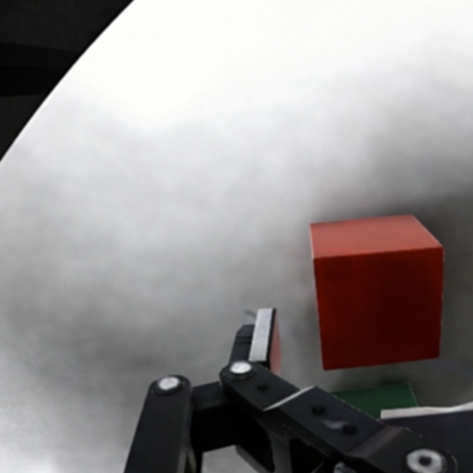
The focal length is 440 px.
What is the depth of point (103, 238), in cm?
20.7
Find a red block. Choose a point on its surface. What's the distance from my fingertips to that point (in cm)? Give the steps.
Where the fingertips would meet: pixel (389, 312), depth ≈ 17.0 cm
Red block: pixel (376, 290), depth ≈ 16.6 cm
Forward = object depth - fingertip depth = 16.6 - 17.0 = -0.4 cm
Right of the fingertips ≈ -0.6 cm
Down from the fingertips ≈ -0.9 cm
Straight-line distance = √(forward² + right² + down²) = √((-0.4)² + (-0.6)² + (-0.9)²) = 1.2 cm
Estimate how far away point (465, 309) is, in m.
0.22
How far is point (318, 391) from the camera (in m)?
0.10
